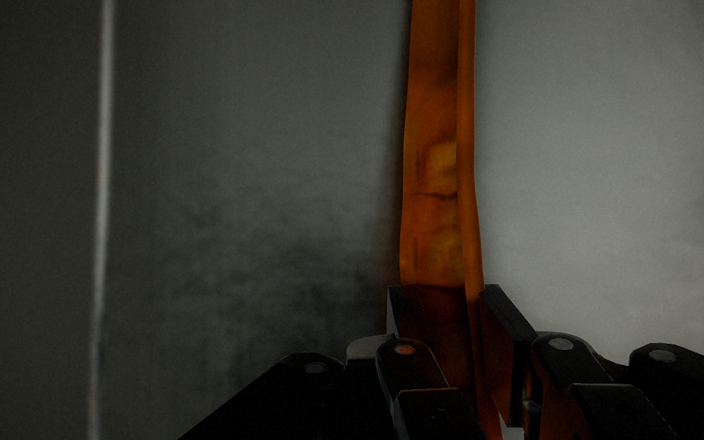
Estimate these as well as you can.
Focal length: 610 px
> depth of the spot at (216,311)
197 mm
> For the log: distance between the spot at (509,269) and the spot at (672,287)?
56 mm
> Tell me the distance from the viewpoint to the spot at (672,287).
205 mm
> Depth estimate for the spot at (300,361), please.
119 mm
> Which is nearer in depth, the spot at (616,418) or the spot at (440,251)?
the spot at (616,418)
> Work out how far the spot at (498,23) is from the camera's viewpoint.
212 mm
